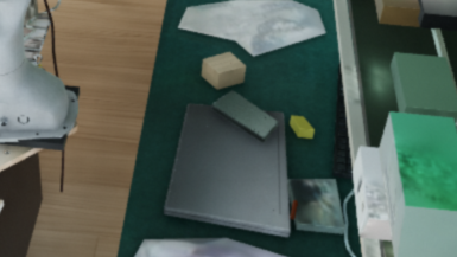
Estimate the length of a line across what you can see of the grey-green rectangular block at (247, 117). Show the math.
Actual size ≈ 13.8 cm
Opposite edges: (219, 98), (271, 133)
Size in the image = √((271 − 219)² + (133 − 98)²) = 63 px
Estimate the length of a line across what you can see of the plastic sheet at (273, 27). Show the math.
Actual size ≈ 36.0 cm
Opposite edges: (178, 26), (325, 29)
Size in the image = √((325 − 178)² + (29 − 26)²) = 147 px
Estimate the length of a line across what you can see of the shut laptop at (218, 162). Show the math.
Actual size ≈ 22.2 cm
Opposite edges: (175, 154), (287, 175)
Size in the image = √((287 − 175)² + (175 − 154)²) = 114 px
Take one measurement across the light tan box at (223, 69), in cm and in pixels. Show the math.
Actual size ≈ 10.1 cm
Opposite edges: (201, 76), (244, 64)
Size in the image = √((244 − 201)² + (76 − 64)²) = 45 px
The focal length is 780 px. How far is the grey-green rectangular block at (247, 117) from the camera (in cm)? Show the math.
Depth = focal length × actual size ÷ size in the image = 780 × 13.8 ÷ 63 = 170.9 cm
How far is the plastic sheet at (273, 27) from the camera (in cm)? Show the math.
Depth = focal length × actual size ÷ size in the image = 780 × 36.0 ÷ 147 = 191.0 cm
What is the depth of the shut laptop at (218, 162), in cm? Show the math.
Depth = focal length × actual size ÷ size in the image = 780 × 22.2 ÷ 114 = 151.9 cm
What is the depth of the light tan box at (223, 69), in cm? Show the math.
Depth = focal length × actual size ÷ size in the image = 780 × 10.1 ÷ 45 = 175.1 cm
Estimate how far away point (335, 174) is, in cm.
155.2
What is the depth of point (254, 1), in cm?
197.9
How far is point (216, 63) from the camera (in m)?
1.725
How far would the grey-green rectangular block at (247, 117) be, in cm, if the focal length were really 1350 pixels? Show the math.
Depth = focal length × actual size ÷ size in the image = 1350 × 13.8 ÷ 63 = 295.7 cm
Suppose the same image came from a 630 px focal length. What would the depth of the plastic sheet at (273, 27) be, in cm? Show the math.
Depth = focal length × actual size ÷ size in the image = 630 × 36.0 ÷ 147 = 154.3 cm
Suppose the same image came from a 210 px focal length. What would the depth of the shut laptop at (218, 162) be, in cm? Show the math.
Depth = focal length × actual size ÷ size in the image = 210 × 22.2 ÷ 114 = 40.9 cm
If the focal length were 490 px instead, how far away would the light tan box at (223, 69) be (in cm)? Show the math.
Depth = focal length × actual size ÷ size in the image = 490 × 10.1 ÷ 45 = 110.0 cm
